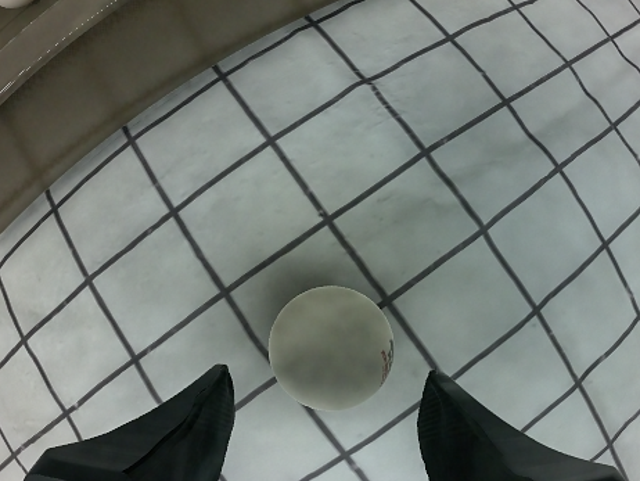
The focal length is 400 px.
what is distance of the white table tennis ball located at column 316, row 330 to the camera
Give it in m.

That's 0.109 m.

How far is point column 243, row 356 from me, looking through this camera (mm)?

Estimated at 145 mm.

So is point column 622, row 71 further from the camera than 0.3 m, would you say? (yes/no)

no

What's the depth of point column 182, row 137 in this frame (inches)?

Around 6.3 in.

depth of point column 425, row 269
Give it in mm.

That's 149 mm.

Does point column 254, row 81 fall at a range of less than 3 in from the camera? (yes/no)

no

